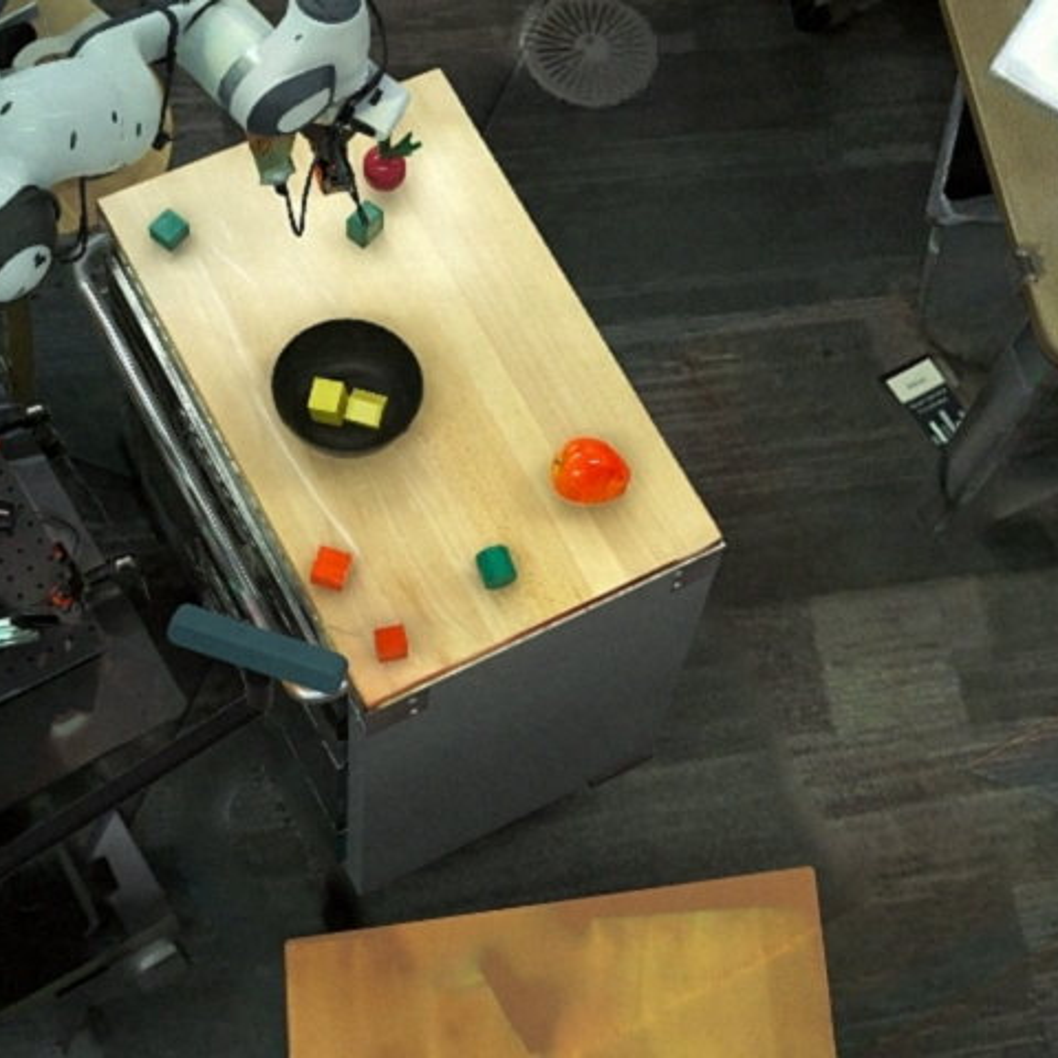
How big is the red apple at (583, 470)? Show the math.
Real size ≈ 8.9 cm
Edges: (551, 470), (629, 470)
Size in the image = 629 − 551 = 78 px
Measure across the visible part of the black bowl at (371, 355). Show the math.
Real size ≈ 16.4 cm
Edges: (295, 335), (398, 438)
Size in the image = √((398 − 295)² + (438 − 335)²) = 146 px
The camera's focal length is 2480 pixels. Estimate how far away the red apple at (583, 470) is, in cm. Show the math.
Depth = focal length × real size / size in the image = 2480 × 8.9 / 78 = 283.0 cm
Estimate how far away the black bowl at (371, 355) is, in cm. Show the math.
Depth = focal length × real size / size in the image = 2480 × 16.4 / 146 = 278.6 cm
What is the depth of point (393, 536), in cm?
278.5
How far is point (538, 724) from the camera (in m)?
3.089
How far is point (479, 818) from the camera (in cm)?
333.0
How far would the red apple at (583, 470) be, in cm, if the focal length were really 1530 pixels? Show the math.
Depth = focal length × real size / size in the image = 1530 × 8.9 / 78 = 174.6 cm
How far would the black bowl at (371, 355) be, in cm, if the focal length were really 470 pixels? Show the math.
Depth = focal length × real size / size in the image = 470 × 16.4 / 146 = 52.8 cm
